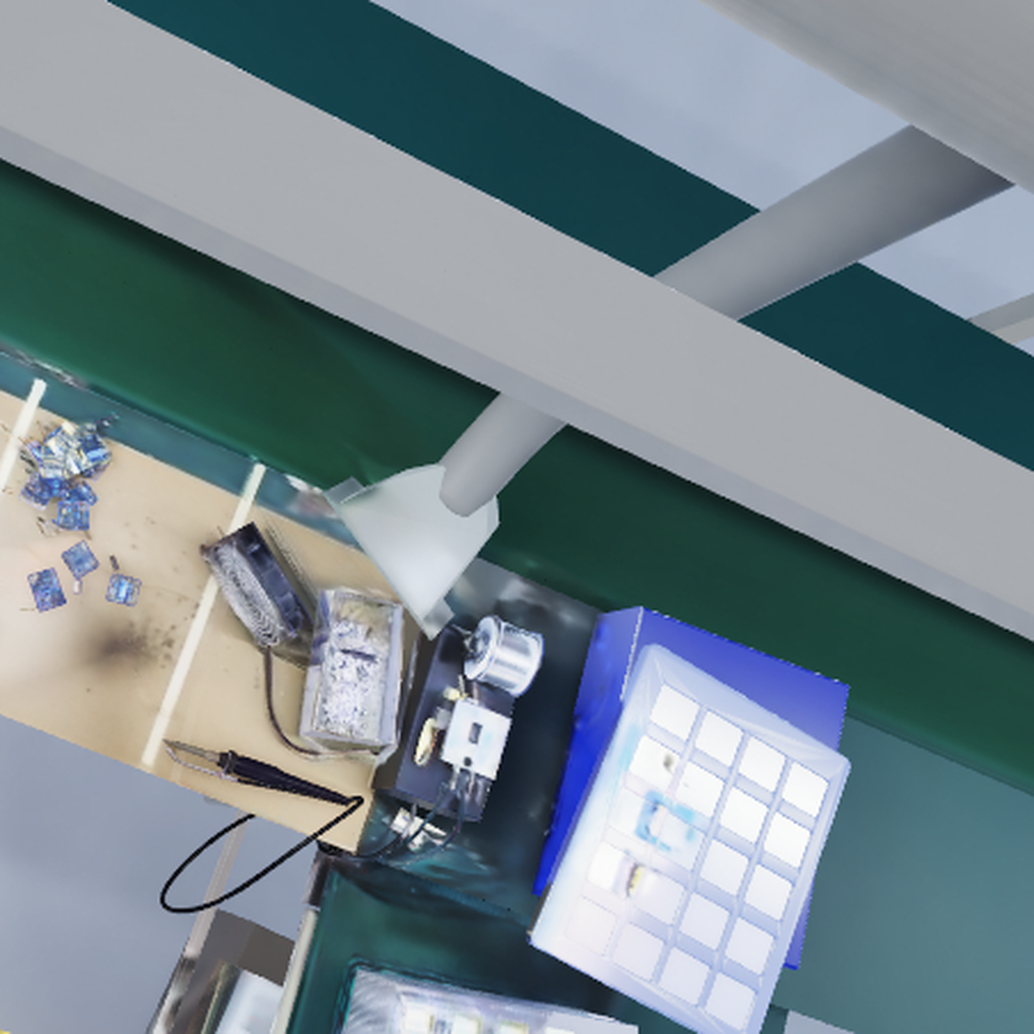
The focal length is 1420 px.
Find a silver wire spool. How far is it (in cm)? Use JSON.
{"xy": [502, 669], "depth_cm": 147.4}
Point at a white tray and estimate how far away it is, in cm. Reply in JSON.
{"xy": [669, 788], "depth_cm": 154.4}
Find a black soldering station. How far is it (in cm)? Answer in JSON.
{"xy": [438, 685], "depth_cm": 152.2}
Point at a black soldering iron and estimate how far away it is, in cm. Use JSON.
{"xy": [264, 778], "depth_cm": 149.1}
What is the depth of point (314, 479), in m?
1.596
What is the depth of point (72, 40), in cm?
56.1
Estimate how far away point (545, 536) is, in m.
1.685
